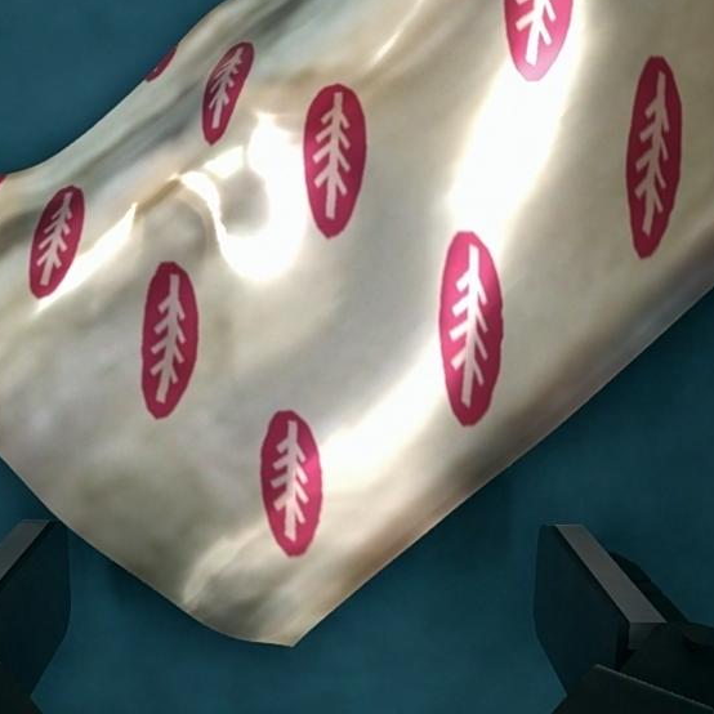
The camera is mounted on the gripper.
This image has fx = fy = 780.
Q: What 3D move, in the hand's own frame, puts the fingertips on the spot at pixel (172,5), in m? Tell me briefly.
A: That's 0.023 m left, 0.101 m up and 0.007 m forward.
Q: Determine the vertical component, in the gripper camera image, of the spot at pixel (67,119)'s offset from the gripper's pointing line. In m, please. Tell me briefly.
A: 0.081 m up relative to the gripper axis.
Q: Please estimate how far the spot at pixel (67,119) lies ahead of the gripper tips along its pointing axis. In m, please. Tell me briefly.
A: Looks like 0.005 m.
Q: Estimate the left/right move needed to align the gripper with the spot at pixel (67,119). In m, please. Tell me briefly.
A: 0.042 m left.
